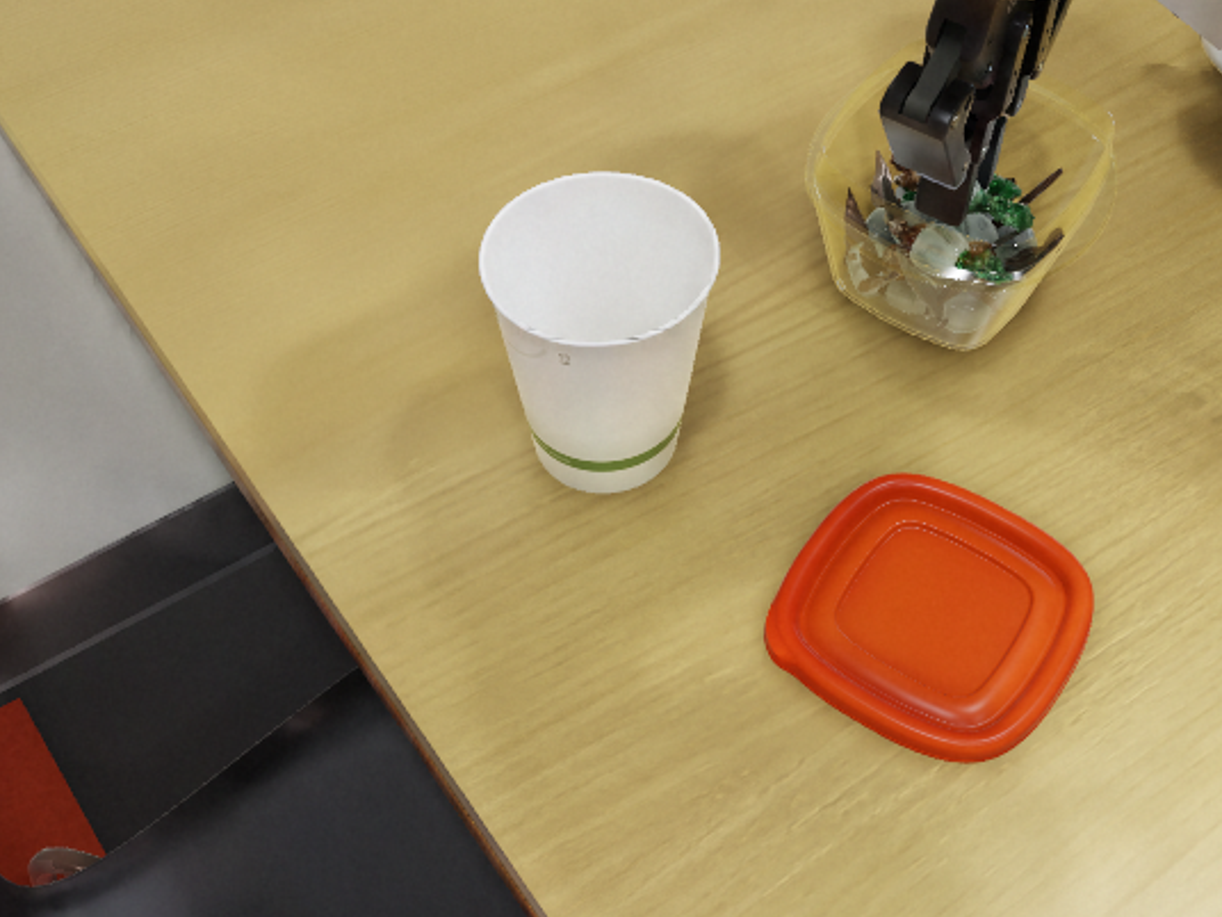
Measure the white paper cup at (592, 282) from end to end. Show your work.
True span ≈ 12.3 cm
Edges: (548, 471), (619, 173)
Apparent span = sqrt((619 - 548)^2 + (471 - 173)^2) = 306 px
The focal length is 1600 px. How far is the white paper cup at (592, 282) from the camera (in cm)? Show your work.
Distance from the camera = focal length * true span / apparent span = 1600 * 12.3 / 306 = 64.3 cm
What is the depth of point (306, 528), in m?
0.65
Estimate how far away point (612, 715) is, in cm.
60.8
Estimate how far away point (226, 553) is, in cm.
150.1
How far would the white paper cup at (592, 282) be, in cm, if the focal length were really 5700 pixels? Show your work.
Distance from the camera = focal length * true span / apparent span = 5700 * 12.3 / 306 = 229.1 cm
